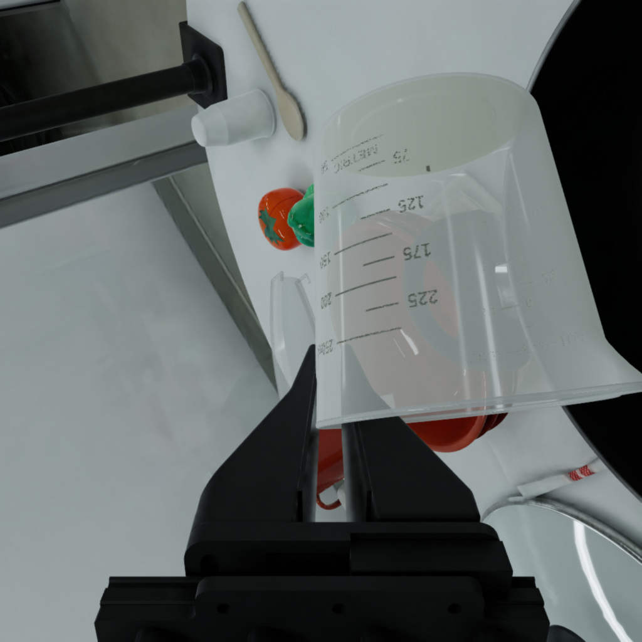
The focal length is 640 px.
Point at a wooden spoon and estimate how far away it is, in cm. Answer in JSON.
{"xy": [286, 108], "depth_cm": 56.9}
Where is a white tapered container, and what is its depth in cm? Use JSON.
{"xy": [239, 120], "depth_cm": 57.8}
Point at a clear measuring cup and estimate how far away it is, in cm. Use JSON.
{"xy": [451, 270], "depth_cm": 14.8}
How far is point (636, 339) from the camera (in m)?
0.31
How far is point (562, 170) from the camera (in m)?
0.28
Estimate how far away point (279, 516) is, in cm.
12.5
